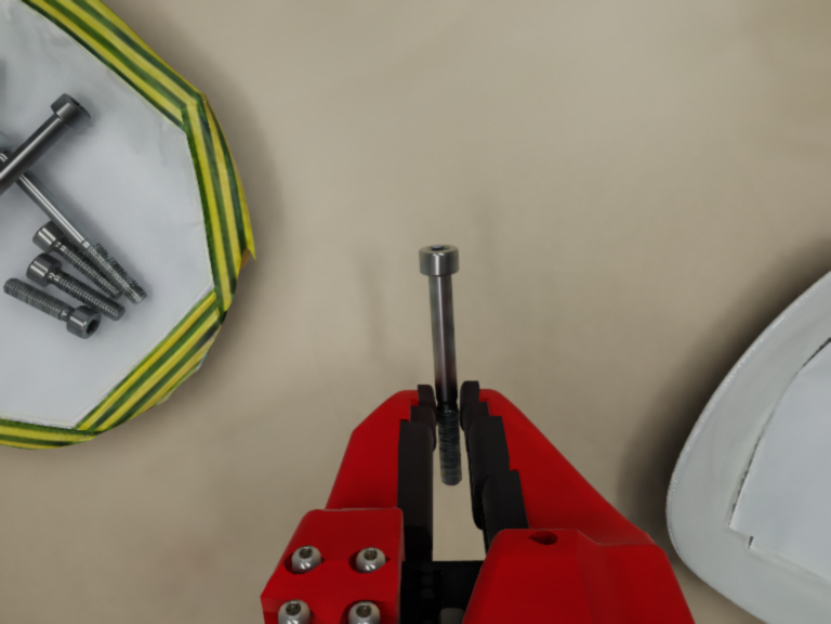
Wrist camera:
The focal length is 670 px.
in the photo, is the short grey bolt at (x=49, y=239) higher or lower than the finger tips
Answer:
The short grey bolt at (x=49, y=239) is higher in the photo.
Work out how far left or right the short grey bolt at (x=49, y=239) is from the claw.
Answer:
Approximately 11.1 cm left.
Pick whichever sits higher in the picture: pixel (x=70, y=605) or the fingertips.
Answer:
In the picture, the fingertips appear higher than pixel (x=70, y=605).
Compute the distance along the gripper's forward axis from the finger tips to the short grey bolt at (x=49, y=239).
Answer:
Still 4.7 cm.
